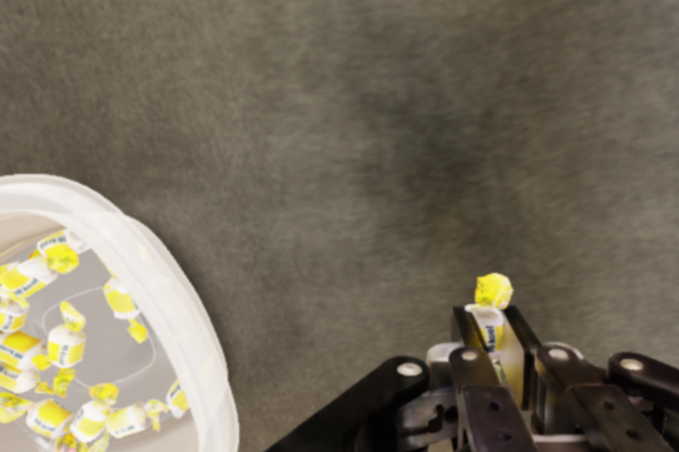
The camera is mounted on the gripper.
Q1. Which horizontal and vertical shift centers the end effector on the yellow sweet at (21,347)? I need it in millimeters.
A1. That's 240 millimetres to the left and 37 millimetres down.

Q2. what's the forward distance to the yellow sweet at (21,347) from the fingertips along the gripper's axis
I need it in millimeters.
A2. Roughly 56 millimetres.

